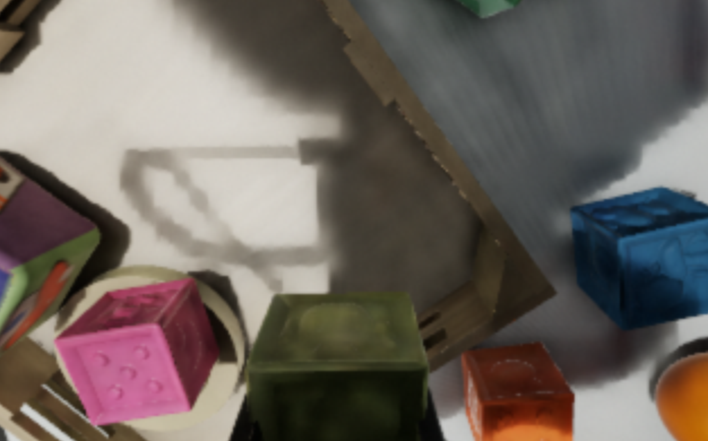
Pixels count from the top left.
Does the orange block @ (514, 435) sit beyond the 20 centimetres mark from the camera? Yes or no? Yes.
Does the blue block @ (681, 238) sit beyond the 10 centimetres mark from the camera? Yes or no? Yes.
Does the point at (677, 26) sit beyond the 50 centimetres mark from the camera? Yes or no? No.
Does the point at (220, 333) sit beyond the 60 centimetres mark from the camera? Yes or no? No.
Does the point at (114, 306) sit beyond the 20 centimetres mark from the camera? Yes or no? Yes.
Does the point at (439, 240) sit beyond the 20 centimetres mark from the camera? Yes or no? Yes.
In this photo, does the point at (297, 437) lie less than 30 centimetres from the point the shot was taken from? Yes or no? Yes.
